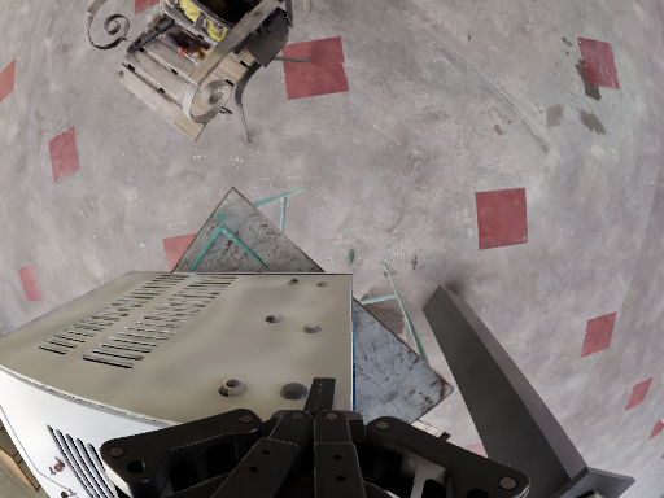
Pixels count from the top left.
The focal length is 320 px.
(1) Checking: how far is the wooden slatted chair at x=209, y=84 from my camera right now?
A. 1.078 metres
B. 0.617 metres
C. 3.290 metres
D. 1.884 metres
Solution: B
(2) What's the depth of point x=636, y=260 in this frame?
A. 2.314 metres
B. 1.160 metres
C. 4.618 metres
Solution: B
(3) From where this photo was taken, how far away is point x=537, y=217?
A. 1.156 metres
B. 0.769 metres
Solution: A
